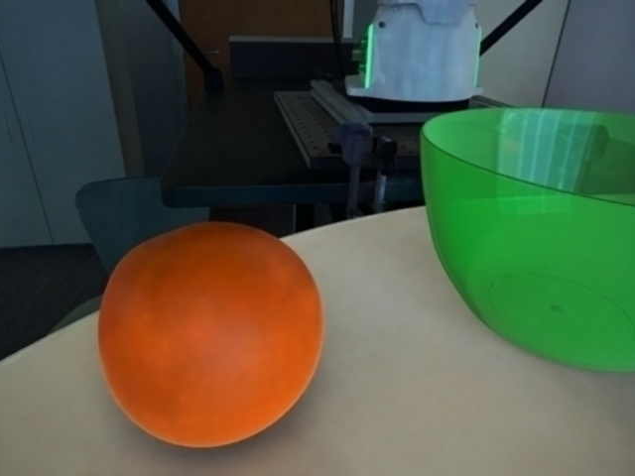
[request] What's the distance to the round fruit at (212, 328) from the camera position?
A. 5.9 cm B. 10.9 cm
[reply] B
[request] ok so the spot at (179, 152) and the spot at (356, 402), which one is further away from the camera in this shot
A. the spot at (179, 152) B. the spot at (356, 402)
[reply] A
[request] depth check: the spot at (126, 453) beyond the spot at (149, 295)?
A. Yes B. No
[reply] A
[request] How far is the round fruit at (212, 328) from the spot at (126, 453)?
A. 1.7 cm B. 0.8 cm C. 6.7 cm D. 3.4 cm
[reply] C
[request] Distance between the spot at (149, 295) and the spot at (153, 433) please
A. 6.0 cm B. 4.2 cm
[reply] B
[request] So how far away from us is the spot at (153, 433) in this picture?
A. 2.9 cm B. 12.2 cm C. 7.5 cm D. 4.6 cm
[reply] B
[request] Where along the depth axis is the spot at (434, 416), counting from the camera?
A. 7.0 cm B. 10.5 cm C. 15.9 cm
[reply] C
